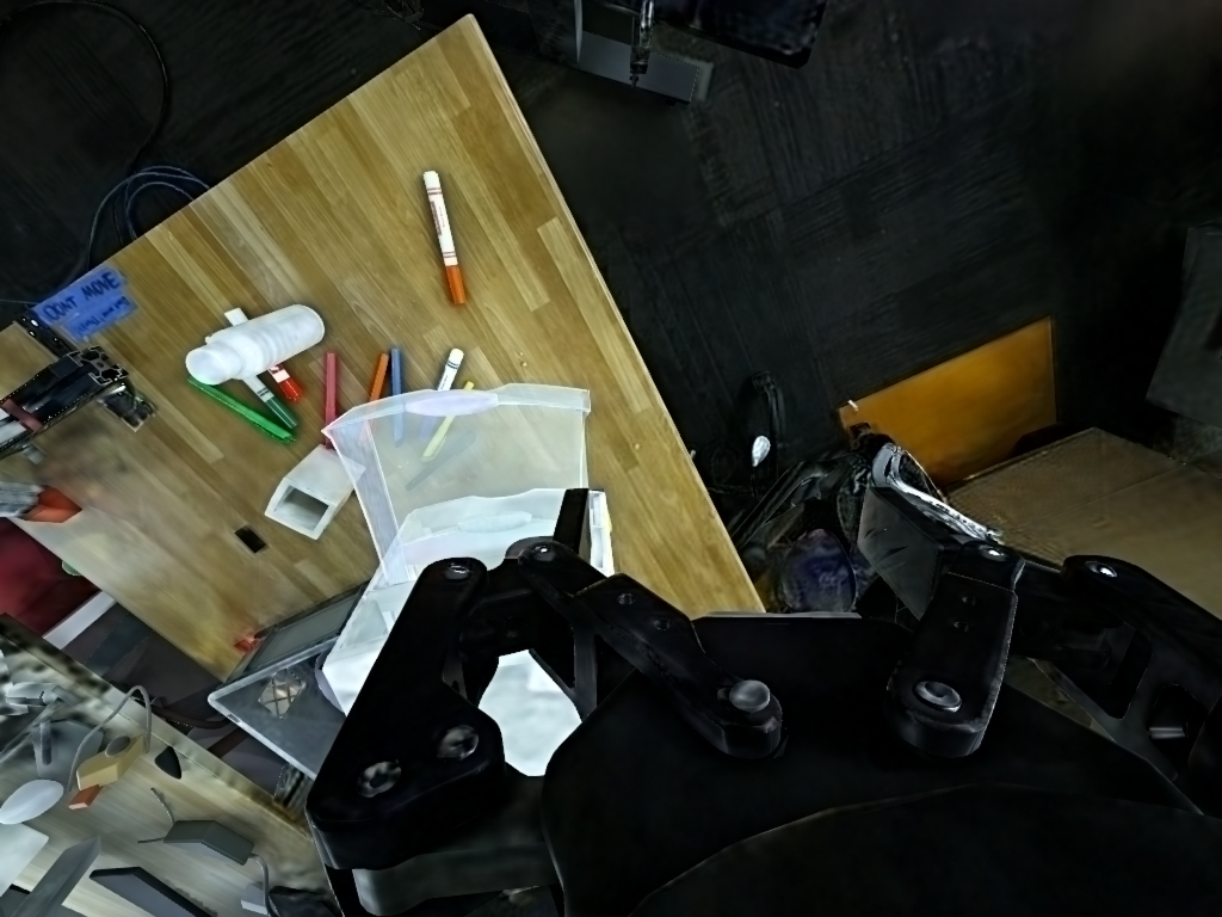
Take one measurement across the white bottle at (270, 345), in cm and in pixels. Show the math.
Physical span ≈ 5.0 cm
Edge pixels: (256, 317), (279, 362)
Apparent span = sqrt((279 - 256)^2 + (362 - 317)^2) = 51 px
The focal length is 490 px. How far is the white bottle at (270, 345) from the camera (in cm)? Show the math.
Depth = focal length * physical span / apparent span = 490 * 5.0 / 51 = 48.0 cm
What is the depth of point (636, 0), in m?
0.468
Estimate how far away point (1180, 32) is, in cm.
113.7
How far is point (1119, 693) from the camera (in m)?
0.100
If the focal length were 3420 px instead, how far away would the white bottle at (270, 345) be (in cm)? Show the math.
Depth = focal length * physical span / apparent span = 3420 * 5.0 / 51 = 335.3 cm
